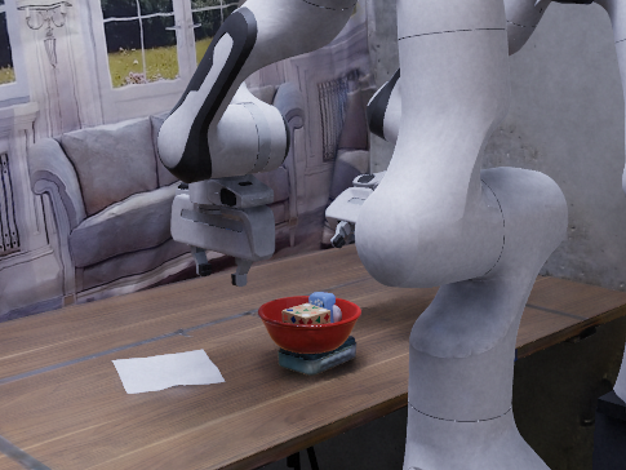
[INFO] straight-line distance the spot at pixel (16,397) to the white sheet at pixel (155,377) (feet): 0.7
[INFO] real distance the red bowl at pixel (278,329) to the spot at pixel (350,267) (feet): 2.3
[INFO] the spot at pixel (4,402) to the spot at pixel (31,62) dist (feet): 2.1
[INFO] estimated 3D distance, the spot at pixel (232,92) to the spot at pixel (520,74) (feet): 3.6
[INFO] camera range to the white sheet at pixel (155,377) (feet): 5.1
